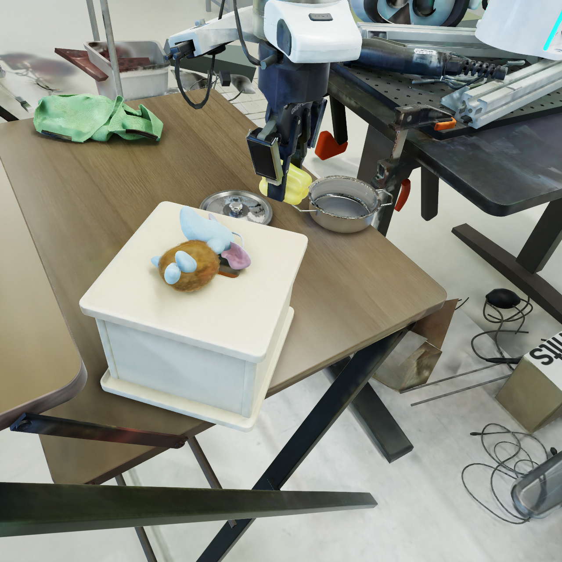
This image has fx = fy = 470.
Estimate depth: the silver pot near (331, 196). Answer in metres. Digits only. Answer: 0.678
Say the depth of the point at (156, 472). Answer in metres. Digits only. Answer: 1.070
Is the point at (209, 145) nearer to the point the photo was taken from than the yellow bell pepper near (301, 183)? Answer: no
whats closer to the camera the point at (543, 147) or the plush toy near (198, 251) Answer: plush toy near (198, 251)
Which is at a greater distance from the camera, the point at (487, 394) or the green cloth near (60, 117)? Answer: point at (487, 394)
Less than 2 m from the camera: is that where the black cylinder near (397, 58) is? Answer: yes
